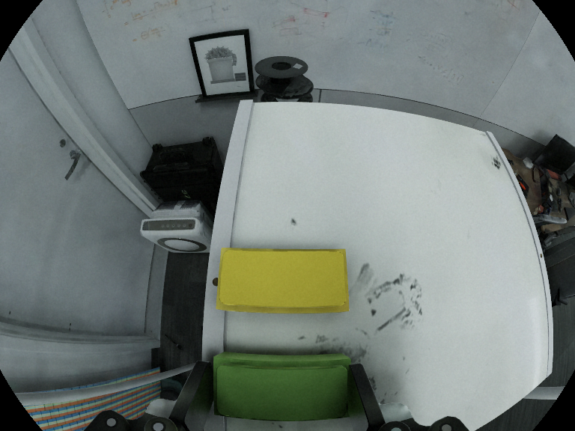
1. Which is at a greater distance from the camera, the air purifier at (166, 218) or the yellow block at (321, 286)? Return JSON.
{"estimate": "air purifier"}
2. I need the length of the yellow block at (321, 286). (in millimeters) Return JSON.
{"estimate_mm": 61}
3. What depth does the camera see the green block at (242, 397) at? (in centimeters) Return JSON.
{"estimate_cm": 7.5}
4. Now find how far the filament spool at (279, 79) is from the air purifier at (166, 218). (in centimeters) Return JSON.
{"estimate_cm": 94.6}
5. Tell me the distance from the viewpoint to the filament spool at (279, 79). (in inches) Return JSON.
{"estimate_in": 28.6}
